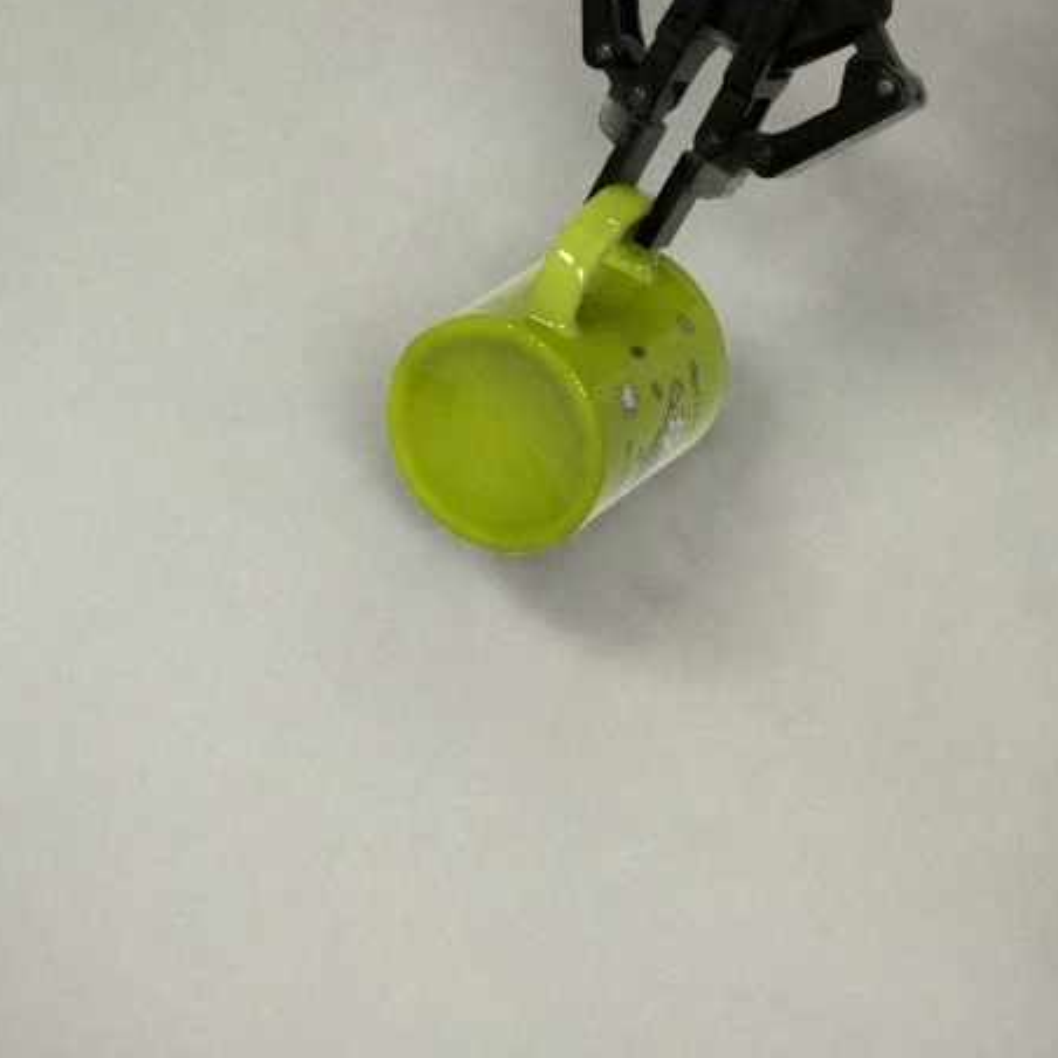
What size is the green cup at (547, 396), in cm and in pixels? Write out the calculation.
Physical span: about 12.4 cm
Edge pixels: (417, 500), (692, 281)
Span in the image = sqrt((692 - 417)^2 + (500 - 281)^2) = 352 px
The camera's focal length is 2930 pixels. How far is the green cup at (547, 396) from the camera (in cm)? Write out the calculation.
Distance = focal length * physical span / span in the image = 2930 * 12.4 / 352 = 103.2 cm
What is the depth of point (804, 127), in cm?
96.6
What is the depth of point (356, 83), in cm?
114.2
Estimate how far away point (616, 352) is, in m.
0.981
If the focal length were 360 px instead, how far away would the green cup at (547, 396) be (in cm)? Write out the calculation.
Distance = focal length * physical span / span in the image = 360 * 12.4 / 352 = 12.7 cm
